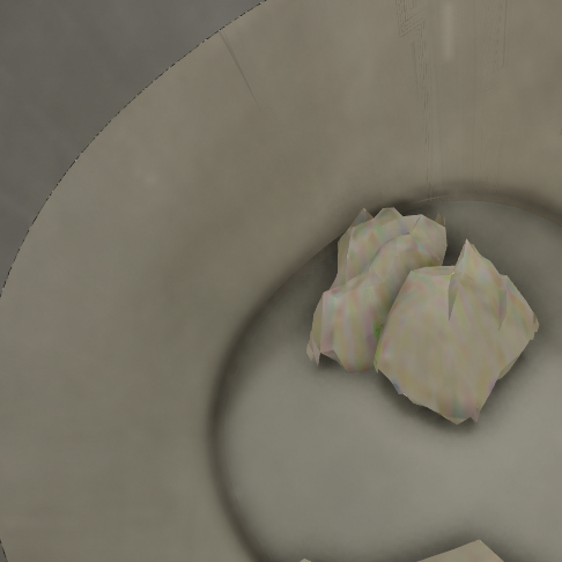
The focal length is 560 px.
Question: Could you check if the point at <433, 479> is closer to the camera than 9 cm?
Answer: No

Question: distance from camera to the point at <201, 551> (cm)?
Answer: 11.0 cm

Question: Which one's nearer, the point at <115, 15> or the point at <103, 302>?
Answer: The point at <115, 15>

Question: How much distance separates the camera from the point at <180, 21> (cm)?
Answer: 7.7 cm

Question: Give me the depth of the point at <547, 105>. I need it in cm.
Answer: 10.8 cm

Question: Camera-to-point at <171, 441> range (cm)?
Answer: 12.3 cm

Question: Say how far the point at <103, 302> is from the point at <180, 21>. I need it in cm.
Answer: 5.0 cm

